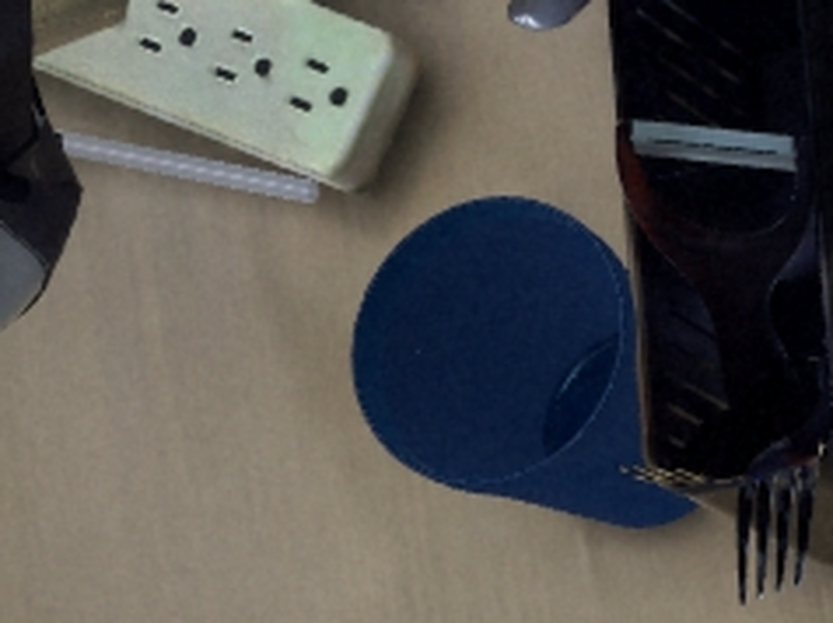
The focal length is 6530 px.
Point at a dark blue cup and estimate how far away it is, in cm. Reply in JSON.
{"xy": [554, 341], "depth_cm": 194.8}
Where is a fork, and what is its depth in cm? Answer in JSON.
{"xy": [806, 449], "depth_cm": 180.7}
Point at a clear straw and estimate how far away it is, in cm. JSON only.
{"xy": [201, 173], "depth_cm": 202.7}
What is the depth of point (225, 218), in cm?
202.8
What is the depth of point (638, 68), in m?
1.87
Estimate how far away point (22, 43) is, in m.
1.54
